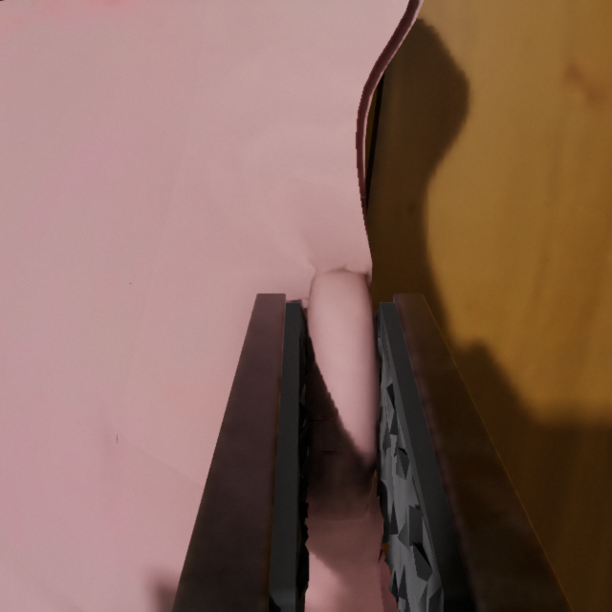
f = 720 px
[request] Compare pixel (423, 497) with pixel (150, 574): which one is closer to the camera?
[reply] Pixel (423, 497) is closer.
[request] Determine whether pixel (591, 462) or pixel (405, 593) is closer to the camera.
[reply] The closer one is pixel (405, 593).
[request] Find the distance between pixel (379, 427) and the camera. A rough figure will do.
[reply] Looks like 4 inches.
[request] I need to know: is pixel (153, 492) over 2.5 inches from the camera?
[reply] yes
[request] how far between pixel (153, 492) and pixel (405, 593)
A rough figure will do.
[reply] Roughly 3 inches.
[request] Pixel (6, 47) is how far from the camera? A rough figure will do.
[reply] I'd estimate 7 inches.
